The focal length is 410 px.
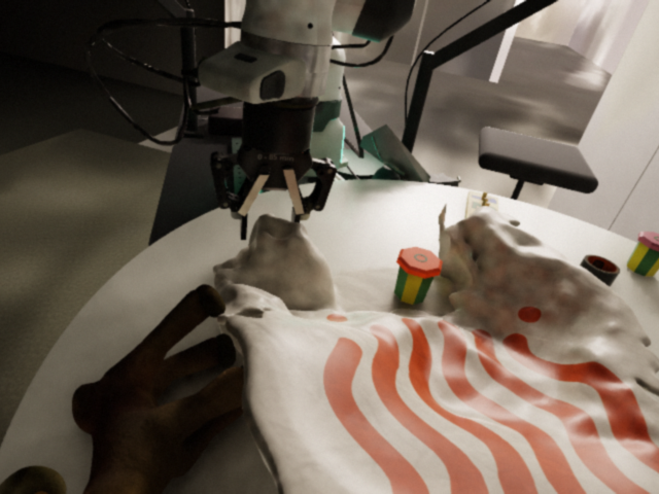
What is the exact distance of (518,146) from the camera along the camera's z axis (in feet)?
5.795

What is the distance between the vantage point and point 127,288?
0.448 meters

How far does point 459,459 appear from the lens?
25.6 cm

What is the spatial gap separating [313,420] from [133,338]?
235mm

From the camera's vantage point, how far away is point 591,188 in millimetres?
1577

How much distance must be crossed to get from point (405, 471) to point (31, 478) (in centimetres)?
20.9

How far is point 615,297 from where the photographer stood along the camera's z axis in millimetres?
424

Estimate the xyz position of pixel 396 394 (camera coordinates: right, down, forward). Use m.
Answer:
(0.050, 0.110, 0.307)

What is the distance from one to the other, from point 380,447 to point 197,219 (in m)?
0.427

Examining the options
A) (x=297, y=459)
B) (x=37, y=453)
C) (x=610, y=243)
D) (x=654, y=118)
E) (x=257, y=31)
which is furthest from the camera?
(x=654, y=118)

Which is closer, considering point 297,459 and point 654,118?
point 297,459

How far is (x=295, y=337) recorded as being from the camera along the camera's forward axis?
0.298 m

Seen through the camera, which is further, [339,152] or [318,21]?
[339,152]

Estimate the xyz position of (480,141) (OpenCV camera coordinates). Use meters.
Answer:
(0.669, -0.469, 1.840)

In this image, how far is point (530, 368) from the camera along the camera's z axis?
0.391 meters

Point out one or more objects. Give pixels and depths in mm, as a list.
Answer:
- orange-lidded striped container [414, 287]: 472 mm
- pink-lidded striped container [640, 254]: 612 mm
- stool [569, 174]: 1585 mm

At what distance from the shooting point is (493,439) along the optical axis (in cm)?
28.7

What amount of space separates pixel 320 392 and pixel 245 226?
27.7 cm
